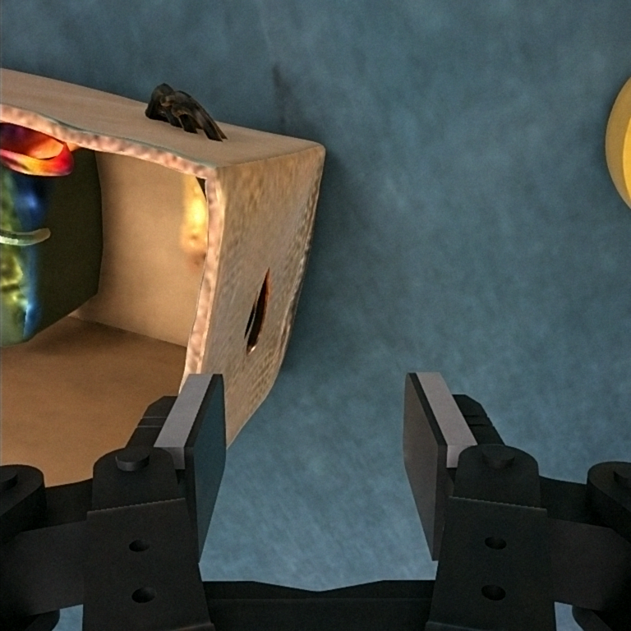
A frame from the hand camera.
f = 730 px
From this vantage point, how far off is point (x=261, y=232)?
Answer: About 0.257 m.
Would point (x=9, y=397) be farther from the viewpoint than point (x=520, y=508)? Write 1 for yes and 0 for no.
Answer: 1
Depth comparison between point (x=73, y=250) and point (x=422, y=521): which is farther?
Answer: Point (x=73, y=250).
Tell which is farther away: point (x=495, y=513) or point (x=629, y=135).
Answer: Point (x=629, y=135).
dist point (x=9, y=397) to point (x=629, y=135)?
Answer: About 0.279 m.
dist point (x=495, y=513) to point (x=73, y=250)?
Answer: About 0.309 m.
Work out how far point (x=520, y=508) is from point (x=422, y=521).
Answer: About 0.048 m.
